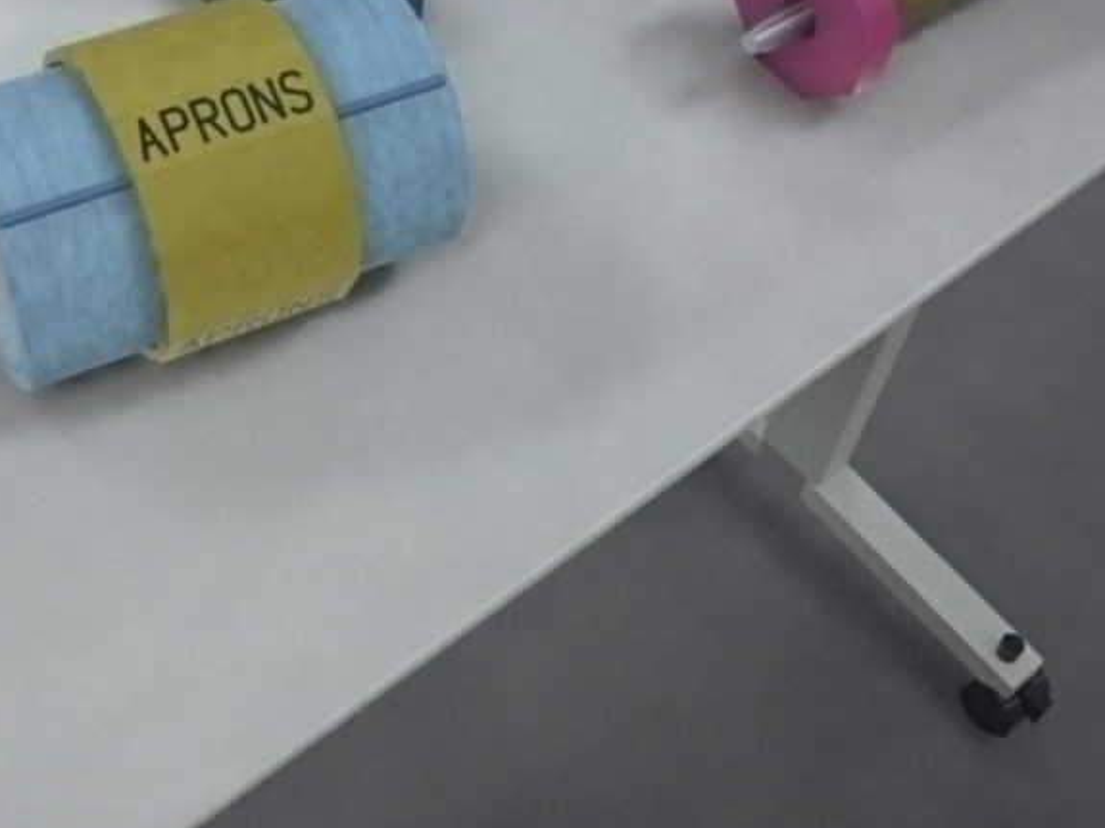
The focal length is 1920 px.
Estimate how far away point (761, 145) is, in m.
0.528
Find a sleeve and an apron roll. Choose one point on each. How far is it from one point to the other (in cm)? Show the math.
Sleeve: pixel (231, 218), depth ≈ 41.8 cm
Apron roll: pixel (75, 241), depth ≈ 40.9 cm
Difference in the image plane ≈ 3.3 cm
Depth difference = 41.8 − 40.9 = 0.9 cm
Straight-line distance = √(difference in the image plane² + depth difference²) = √(3.3² + 0.9²) = 3.4 cm
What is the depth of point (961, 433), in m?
1.453
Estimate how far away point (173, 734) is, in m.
0.408
